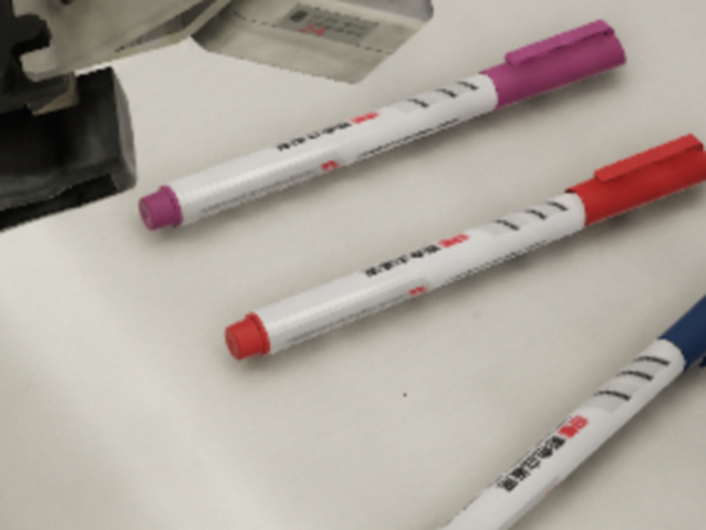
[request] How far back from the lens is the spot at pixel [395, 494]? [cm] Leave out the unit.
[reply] 63.5
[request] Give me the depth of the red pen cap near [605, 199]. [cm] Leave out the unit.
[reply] 67.6
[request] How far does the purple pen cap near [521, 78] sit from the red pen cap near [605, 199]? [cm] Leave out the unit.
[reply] 4.1
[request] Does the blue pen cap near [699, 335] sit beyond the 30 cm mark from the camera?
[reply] Yes.
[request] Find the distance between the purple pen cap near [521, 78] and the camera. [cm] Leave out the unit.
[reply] 68.9
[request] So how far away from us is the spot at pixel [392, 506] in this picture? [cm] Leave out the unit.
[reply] 63.4
